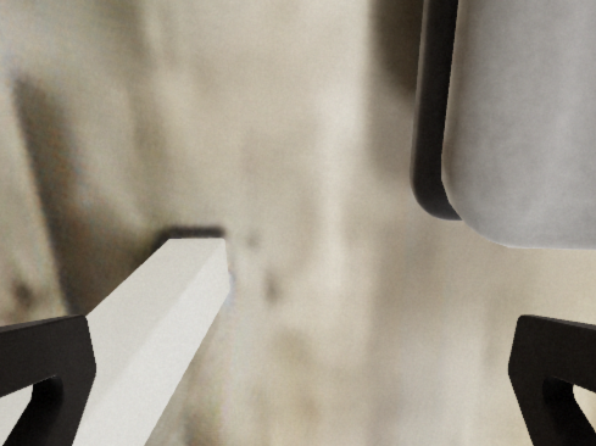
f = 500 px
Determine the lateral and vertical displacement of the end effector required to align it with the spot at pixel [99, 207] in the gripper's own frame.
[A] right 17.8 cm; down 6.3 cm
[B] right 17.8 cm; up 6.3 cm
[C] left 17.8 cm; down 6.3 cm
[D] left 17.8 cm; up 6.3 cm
C

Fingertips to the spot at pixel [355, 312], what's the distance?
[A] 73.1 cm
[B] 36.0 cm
B

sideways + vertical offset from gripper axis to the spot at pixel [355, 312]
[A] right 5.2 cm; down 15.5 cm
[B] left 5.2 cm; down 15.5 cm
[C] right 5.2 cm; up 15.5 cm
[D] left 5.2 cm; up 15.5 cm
A

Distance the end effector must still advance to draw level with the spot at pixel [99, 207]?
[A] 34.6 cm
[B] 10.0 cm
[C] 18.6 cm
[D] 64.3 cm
A

